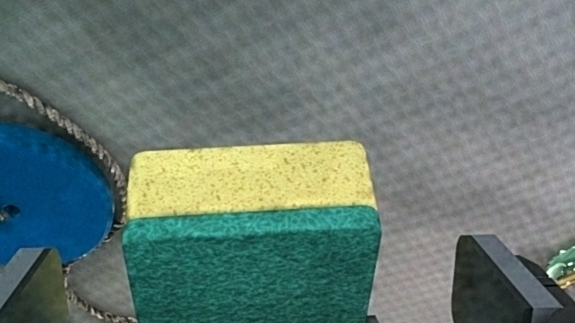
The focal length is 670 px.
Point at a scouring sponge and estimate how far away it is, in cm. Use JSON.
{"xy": [275, 250], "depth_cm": 15.0}
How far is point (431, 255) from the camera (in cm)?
44.0
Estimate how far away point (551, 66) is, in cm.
32.7
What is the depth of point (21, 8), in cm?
28.2
